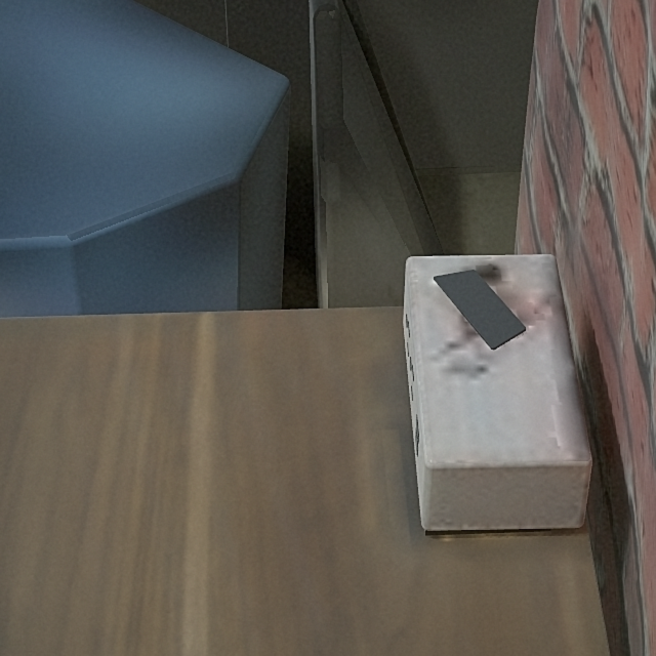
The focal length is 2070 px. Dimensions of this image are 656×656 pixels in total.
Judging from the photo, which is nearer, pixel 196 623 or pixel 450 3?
pixel 196 623

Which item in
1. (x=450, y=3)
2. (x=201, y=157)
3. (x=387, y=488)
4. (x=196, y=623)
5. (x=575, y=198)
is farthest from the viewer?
(x=450, y=3)

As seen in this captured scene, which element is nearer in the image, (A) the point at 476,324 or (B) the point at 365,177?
(A) the point at 476,324

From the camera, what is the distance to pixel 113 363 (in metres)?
1.000

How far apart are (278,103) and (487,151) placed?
1.759 feet

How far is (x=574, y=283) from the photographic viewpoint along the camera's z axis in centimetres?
104.2

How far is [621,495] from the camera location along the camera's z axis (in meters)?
0.943

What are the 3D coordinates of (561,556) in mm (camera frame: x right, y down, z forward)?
(102, 100, 905)

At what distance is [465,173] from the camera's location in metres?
2.505

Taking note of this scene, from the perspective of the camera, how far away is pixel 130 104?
78.64 inches

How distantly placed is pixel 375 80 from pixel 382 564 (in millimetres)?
1319

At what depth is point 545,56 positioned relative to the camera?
110.8cm

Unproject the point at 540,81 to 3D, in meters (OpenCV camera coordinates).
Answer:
(0.116, -0.134, 1.130)

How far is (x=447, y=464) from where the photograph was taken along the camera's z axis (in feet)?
2.897

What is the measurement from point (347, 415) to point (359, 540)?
0.257 feet

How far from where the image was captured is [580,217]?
1012 millimetres

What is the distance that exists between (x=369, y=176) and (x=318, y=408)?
1.118 m
